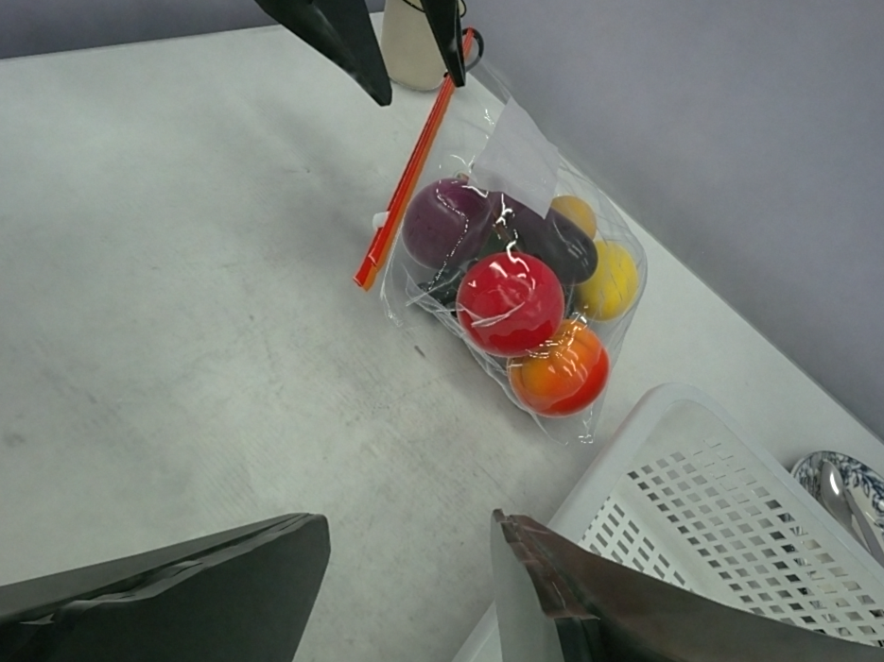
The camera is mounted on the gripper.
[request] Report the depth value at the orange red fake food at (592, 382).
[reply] 27.6 centimeters
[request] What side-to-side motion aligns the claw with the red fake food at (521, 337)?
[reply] right by 4.7 centimeters
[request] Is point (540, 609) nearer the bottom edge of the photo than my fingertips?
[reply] yes
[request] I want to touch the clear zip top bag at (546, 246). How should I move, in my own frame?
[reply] right by 6.1 centimeters, up by 1.9 centimeters and forward by 17.6 centimeters
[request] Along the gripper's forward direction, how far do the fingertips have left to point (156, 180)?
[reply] 26.7 centimeters
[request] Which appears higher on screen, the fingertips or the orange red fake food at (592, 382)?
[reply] the orange red fake food at (592, 382)
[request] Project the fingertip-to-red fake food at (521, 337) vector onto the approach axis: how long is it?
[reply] 16.5 centimeters
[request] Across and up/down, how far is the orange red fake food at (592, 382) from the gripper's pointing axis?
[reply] right by 9.8 centimeters and down by 7.5 centimeters
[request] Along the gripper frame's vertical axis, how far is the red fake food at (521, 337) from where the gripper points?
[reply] down by 3.8 centimeters
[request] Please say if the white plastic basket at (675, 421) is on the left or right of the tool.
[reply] right
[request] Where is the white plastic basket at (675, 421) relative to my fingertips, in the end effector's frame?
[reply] right by 15.4 centimeters, down by 9.8 centimeters and forward by 15.7 centimeters
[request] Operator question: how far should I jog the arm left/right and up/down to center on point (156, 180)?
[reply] left by 23.6 centimeters and up by 5.2 centimeters
